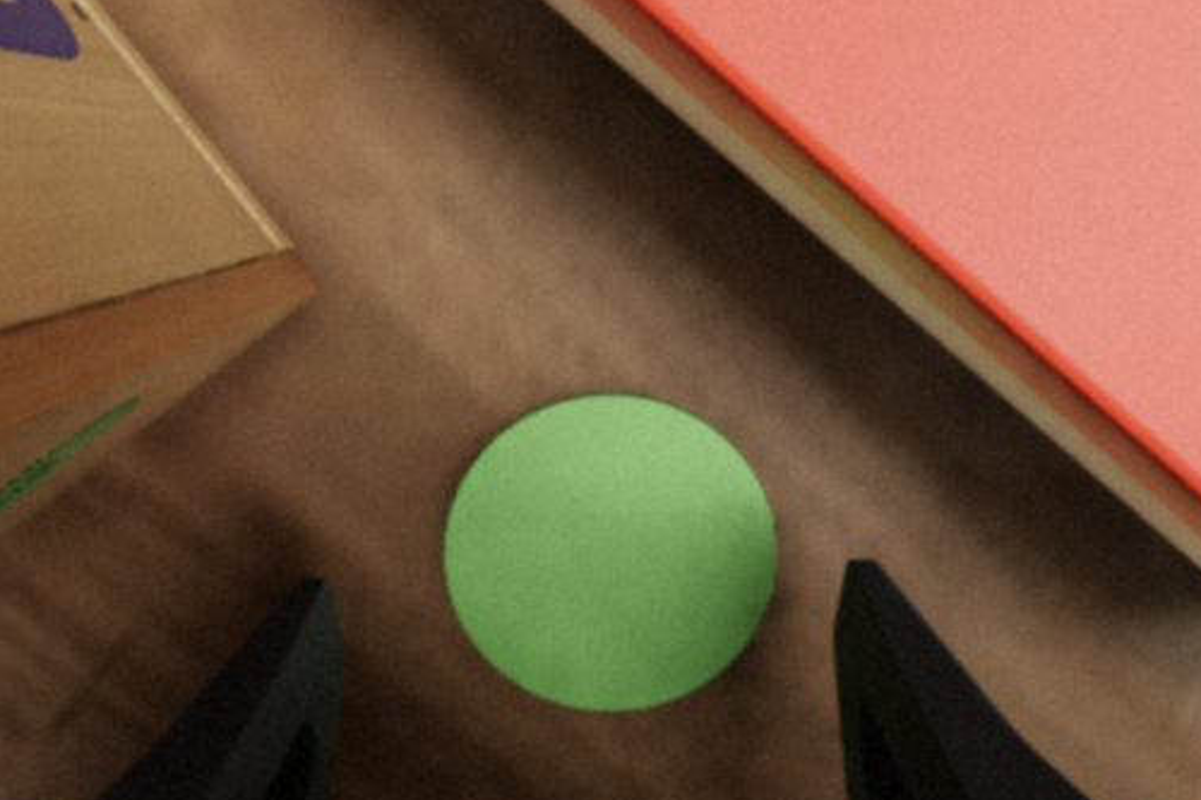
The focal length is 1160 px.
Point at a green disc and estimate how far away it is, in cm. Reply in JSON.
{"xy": [592, 580], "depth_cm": 15.2}
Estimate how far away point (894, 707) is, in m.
0.106
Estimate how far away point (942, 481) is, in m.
0.152
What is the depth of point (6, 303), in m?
0.079
